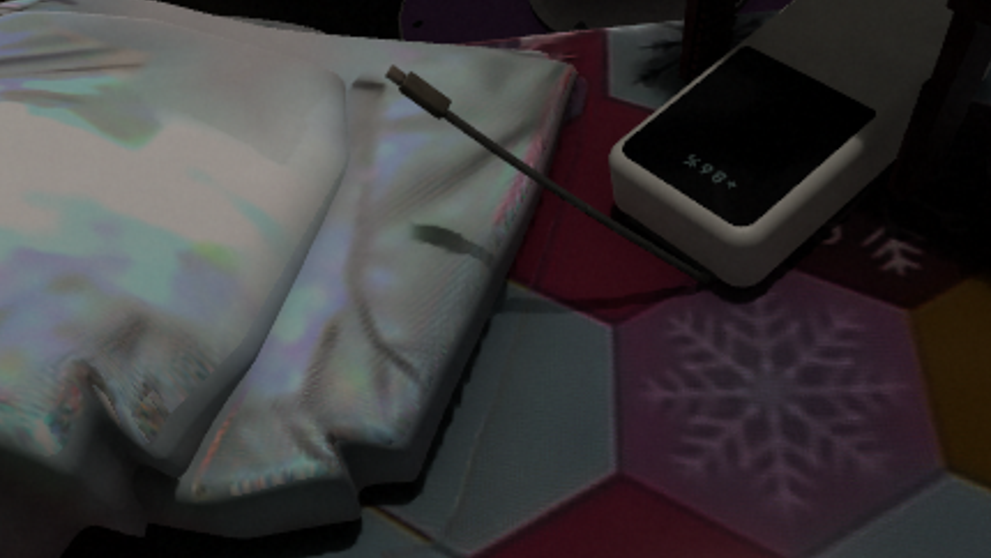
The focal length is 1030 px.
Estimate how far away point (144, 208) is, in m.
0.335
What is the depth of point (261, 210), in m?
0.349
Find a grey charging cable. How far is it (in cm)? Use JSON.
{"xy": [434, 107], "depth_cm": 31.8}
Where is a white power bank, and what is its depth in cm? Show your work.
Location: (819, 123)
Edges: (738, 44), (857, 191)
Size in the image = √((857 - 738)² + (191 - 44)²) = 189 px
Actual size ≈ 7.1 cm
Distance = focal length · actual size / size in the image = 1030 · 7.1 / 189 = 38.7 cm
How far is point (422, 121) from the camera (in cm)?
40.0
